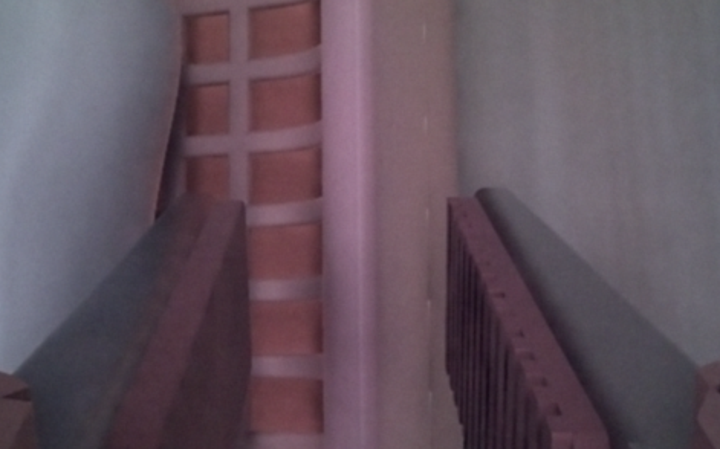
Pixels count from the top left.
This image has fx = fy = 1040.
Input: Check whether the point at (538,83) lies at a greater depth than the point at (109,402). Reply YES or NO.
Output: YES
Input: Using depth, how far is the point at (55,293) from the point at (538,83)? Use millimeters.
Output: 68 mm
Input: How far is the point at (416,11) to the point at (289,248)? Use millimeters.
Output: 38 mm
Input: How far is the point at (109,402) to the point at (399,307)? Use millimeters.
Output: 59 mm
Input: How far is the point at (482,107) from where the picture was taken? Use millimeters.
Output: 140 mm
